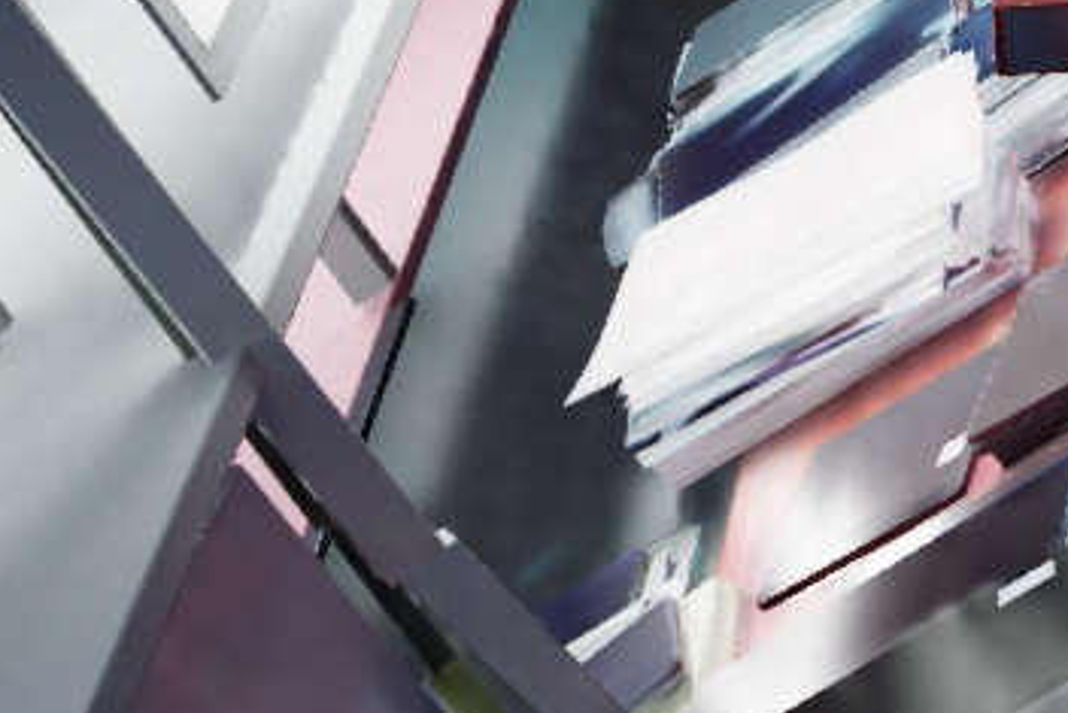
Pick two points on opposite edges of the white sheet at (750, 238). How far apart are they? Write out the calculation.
Actual size ≈ 30.8 cm
Edges: (607, 319), (982, 110)
Size in pixels = sqrt((982 - 607)^2 + (319 - 110)^2) = 429 px
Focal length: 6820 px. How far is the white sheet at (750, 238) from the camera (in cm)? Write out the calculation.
Depth = focal length * actual size / size in pixels = 6820 * 30.8 / 429 = 489.6 cm
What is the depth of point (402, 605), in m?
3.923
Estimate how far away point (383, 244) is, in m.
6.059
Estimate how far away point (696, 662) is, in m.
4.232
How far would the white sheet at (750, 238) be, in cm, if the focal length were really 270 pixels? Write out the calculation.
Depth = focal length * actual size / size in pixels = 270 * 30.8 / 429 = 19.4 cm
